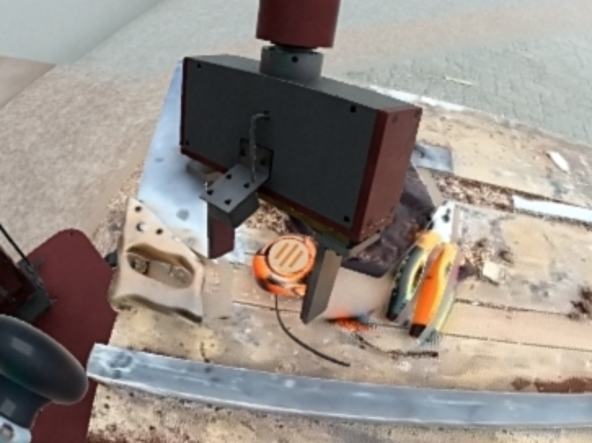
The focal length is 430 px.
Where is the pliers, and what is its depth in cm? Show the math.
Pixel: (413, 276)
Opposite edges: (403, 260), (448, 275)
Apparent size = √((448 − 403)² + (275 − 260)²) = 47 px
Actual size ≈ 5.6 cm
Distance = focal length × actual size / apparent size = 430 × 5.6 / 47 = 51.2 cm
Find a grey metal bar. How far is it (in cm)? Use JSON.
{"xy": [568, 407], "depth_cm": 39.1}
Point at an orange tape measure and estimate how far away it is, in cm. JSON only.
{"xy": [269, 263], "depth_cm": 44.9}
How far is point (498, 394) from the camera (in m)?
0.398
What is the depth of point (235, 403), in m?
0.384
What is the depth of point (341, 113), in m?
0.205
